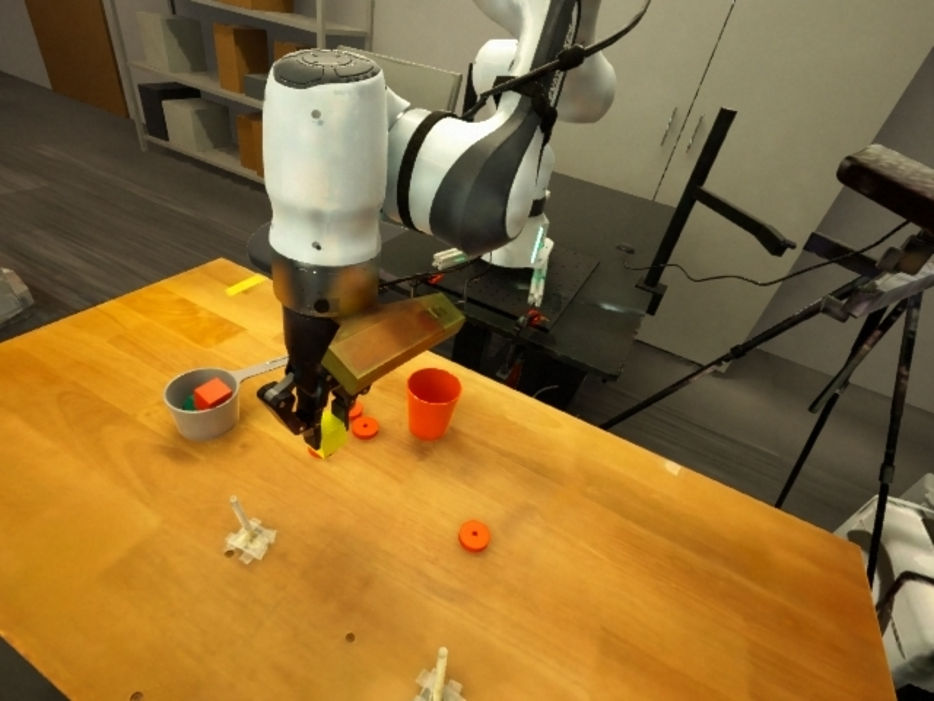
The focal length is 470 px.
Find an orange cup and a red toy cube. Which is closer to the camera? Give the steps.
Orange cup: at (440, 390), depth ≈ 69.4 cm
Red toy cube: at (212, 389), depth ≈ 58.8 cm
Depths: 58.8 < 69.4
Answer: red toy cube
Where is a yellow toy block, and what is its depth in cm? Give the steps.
Pixel: (334, 434)
Endpoints: (326, 456), (337, 417)
Apparent size = sqrt((337 - 326)^2 + (456 - 417)^2) = 41 px
Physical size ≈ 4.3 cm
Distance = focal length * physical size / apparent size = 470 * 4.3 / 41 = 49.3 cm
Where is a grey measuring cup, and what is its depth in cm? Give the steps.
Pixel: (203, 427)
Endpoints: (224, 369), (233, 427)
Apparent size = sqrt((233 - 224)^2 + (427 - 369)^2) = 59 px
Physical size ≈ 8.0 cm
Distance = focal length * physical size / apparent size = 470 * 8.0 / 59 = 63.7 cm
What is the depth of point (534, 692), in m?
0.45
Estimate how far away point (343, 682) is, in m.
0.43
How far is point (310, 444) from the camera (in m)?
0.50
